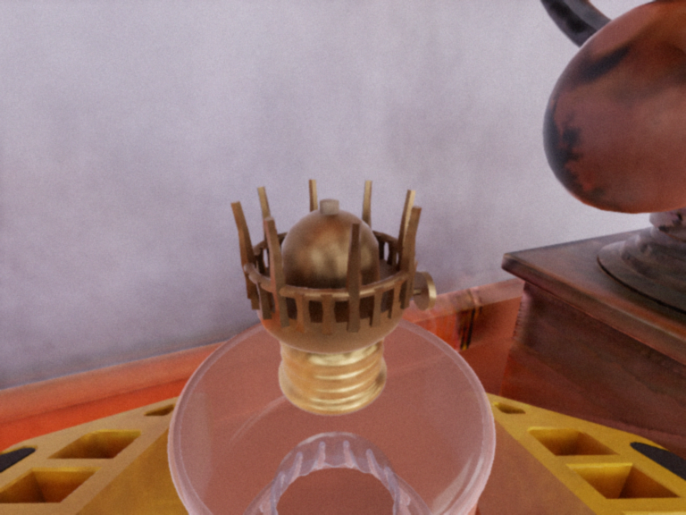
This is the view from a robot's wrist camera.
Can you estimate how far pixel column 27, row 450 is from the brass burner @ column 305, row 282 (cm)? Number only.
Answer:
5.9
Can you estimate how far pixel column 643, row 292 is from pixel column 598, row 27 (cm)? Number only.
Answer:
6.8
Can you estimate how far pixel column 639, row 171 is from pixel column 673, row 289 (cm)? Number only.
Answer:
7.6
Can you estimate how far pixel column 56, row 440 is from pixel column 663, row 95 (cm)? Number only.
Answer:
10.6
